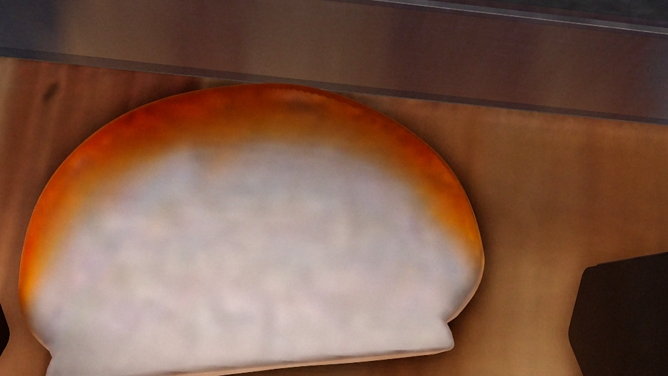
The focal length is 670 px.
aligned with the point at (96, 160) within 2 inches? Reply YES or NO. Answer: YES
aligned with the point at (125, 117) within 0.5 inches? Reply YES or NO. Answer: NO
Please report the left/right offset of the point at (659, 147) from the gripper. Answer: 6 centimetres to the right.
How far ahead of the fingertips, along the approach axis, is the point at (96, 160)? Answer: About 1 centimetre along the axis.
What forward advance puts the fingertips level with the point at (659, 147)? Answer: Around 3 centimetres to go.
